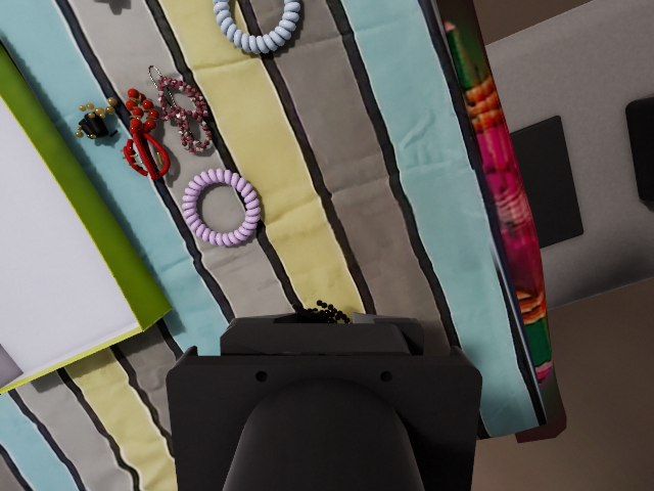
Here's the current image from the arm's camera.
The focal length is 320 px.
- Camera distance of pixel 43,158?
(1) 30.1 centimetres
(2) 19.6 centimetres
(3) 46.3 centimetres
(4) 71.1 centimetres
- (2) 19.6 centimetres
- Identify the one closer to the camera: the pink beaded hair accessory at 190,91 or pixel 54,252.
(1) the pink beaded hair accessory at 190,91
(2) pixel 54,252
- (1) the pink beaded hair accessory at 190,91
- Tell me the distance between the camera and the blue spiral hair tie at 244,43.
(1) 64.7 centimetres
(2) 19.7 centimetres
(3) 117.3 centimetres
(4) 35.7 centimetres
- (2) 19.7 centimetres
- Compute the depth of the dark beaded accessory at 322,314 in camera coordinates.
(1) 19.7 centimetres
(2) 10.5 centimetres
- (1) 19.7 centimetres
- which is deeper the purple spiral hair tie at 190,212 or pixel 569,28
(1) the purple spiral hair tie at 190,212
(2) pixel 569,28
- (2) pixel 569,28
